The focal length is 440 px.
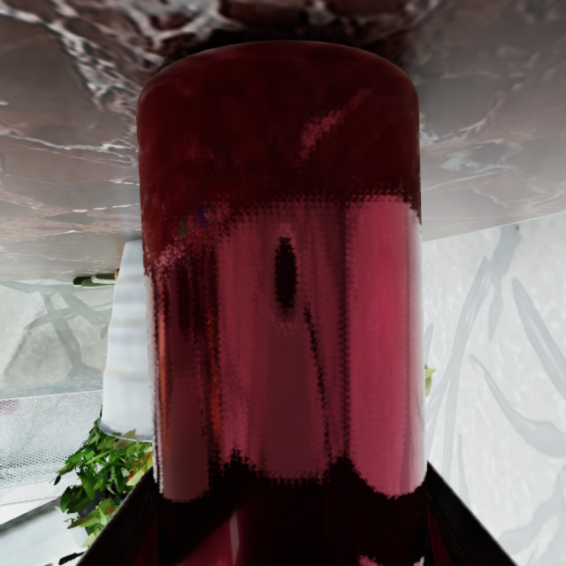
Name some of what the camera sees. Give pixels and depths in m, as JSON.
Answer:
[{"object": "red bottle", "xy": [243, 294], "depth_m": 0.061}, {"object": "white wire mesh basket", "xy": [4, 392], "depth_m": 0.776}]

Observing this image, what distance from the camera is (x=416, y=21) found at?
64 mm

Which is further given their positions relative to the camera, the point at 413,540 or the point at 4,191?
the point at 4,191

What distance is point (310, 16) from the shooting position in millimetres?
61

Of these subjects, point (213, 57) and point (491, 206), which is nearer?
point (213, 57)

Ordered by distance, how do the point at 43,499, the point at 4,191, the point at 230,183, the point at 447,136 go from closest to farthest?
the point at 230,183, the point at 447,136, the point at 4,191, the point at 43,499

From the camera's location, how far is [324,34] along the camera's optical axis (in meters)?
0.066

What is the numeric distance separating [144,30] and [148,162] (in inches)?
0.72

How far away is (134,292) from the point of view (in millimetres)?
263

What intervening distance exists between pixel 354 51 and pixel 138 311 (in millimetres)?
226

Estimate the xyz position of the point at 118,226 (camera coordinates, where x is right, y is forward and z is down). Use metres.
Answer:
(-0.088, 0.235, -0.030)

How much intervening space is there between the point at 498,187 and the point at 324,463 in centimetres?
16.2

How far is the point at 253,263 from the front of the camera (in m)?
0.060

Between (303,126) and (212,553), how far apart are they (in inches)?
2.45

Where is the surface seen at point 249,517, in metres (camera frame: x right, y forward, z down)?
(-0.005, 0.062, 0.033)

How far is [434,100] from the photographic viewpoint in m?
0.092

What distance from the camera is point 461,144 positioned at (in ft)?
0.403

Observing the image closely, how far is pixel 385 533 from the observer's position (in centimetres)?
6.5
